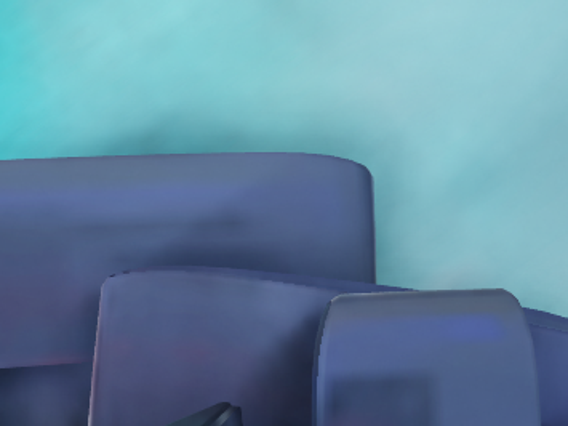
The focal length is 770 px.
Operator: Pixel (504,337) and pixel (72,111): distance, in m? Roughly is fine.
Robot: 0.08 m
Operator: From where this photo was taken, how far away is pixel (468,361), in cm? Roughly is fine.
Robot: 9 cm
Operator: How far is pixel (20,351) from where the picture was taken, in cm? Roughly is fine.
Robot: 10 cm
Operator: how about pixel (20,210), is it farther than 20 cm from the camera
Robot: no
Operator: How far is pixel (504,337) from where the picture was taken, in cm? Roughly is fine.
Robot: 9 cm
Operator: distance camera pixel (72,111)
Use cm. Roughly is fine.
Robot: 13 cm
